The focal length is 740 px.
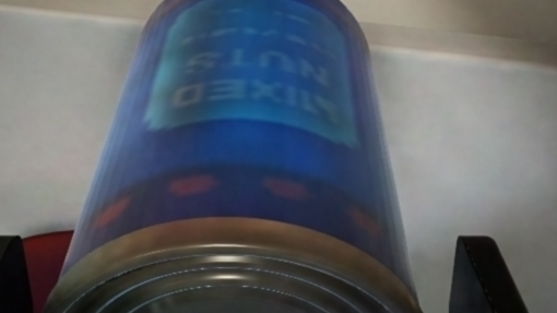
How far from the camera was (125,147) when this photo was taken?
15.2cm

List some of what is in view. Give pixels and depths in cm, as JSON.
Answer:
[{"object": "blue cylindrical container", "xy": [246, 80], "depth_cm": 15.8}]

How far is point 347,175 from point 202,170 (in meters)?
0.029

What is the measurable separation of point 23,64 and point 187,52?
0.260ft

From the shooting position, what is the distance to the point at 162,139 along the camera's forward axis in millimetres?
145

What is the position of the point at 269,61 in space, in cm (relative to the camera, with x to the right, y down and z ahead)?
(-0.2, -2.1, 16.5)

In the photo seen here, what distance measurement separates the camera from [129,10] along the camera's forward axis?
223 millimetres

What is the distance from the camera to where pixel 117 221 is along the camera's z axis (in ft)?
0.427

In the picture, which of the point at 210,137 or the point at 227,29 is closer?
the point at 210,137

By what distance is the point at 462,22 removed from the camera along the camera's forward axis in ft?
0.942

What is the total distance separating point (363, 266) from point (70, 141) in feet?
0.490

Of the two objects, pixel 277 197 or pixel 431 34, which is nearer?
pixel 277 197

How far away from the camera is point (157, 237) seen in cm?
11.9

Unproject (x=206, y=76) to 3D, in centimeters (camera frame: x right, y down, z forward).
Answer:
(-1.5, -1.7, 16.0)

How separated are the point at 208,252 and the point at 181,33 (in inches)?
3.20

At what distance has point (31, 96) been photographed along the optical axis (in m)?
0.234

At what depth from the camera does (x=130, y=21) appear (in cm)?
21.9

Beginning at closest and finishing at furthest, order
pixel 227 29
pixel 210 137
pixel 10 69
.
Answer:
pixel 210 137 → pixel 227 29 → pixel 10 69
